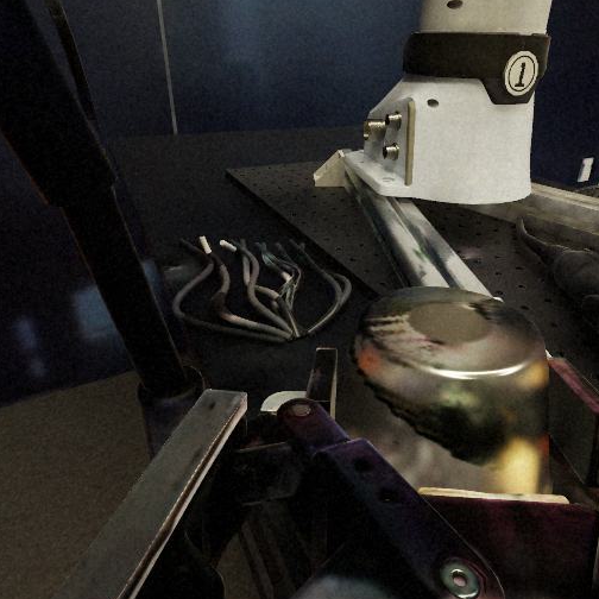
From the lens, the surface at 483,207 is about 512 millimetres away.
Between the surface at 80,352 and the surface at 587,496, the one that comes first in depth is the surface at 587,496.
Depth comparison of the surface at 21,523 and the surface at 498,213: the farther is the surface at 21,523.
